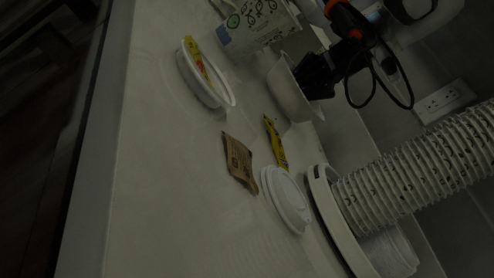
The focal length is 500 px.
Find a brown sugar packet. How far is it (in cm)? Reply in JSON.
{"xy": [238, 166], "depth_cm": 49.2}
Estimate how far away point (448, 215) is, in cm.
84.2
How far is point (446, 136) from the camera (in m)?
0.67
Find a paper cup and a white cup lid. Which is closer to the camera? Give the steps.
Paper cup: at (258, 32), depth ≈ 71.8 cm
White cup lid: at (279, 183), depth ≈ 54.7 cm
Depths: 54.7 < 71.8
Closer: white cup lid
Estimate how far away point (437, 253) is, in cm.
81.1
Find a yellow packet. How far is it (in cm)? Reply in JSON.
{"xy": [277, 148], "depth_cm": 68.3}
